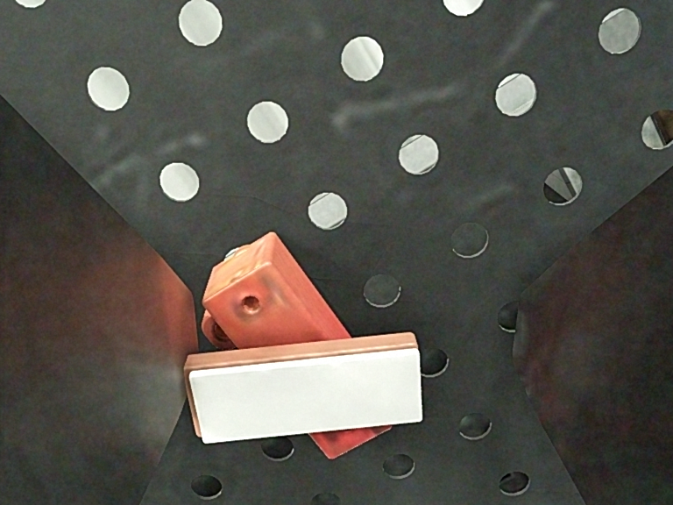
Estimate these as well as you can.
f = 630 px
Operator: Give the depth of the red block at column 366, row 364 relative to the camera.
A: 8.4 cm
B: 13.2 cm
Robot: A
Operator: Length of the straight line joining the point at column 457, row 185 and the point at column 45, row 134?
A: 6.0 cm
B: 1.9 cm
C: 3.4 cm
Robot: A
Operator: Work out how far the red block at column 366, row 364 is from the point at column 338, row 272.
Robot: 1.9 cm
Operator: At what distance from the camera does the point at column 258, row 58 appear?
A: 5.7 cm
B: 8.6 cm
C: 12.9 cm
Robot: B
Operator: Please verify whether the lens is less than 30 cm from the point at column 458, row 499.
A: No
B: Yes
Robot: B
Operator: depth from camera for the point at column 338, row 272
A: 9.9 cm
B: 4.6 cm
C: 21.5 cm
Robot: A
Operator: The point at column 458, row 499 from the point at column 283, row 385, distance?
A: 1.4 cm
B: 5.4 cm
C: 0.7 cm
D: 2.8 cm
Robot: B
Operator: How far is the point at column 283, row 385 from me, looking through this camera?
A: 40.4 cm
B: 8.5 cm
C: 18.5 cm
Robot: B
